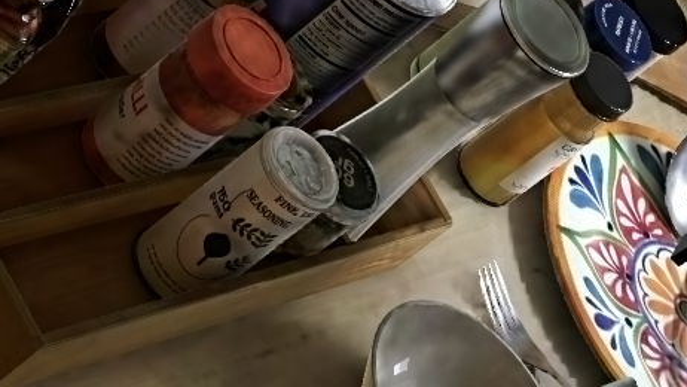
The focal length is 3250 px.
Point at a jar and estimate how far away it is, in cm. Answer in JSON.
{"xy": [167, 115], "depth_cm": 169.0}
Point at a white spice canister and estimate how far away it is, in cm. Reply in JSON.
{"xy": [272, 176], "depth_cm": 164.7}
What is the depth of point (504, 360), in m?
1.819
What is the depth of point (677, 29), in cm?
205.3
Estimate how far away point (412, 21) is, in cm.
177.7
